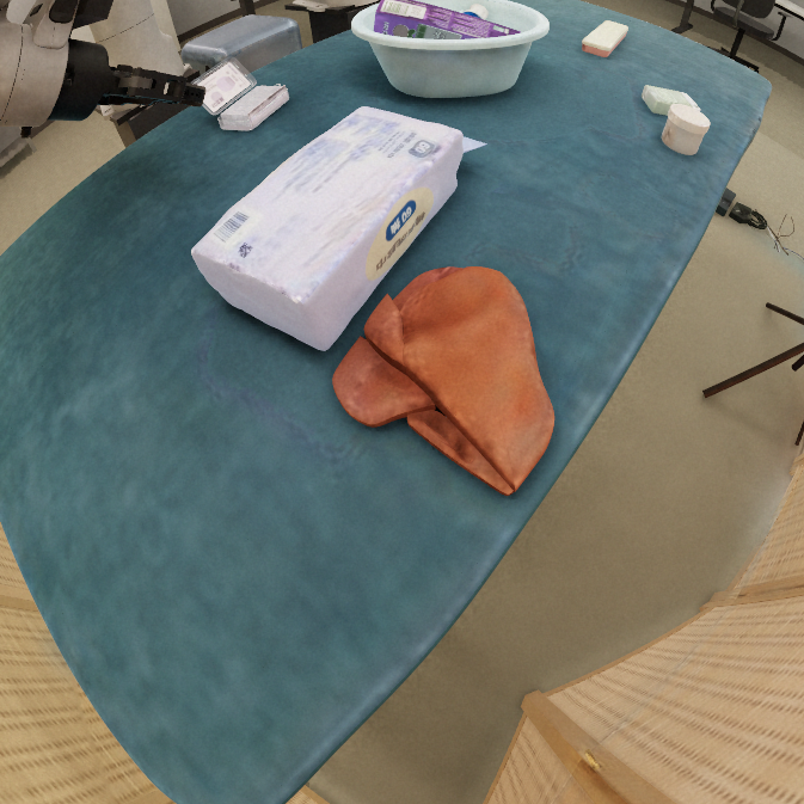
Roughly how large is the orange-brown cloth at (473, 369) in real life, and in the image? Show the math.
Actual span ≈ 13.5 cm
Edges: (369, 316), (552, 409)
Span in the image = sqrt((552 - 369)^2 + (409 - 316)^2) = 205 px
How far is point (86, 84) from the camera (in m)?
0.232
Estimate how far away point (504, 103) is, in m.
0.497
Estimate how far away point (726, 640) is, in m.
0.586
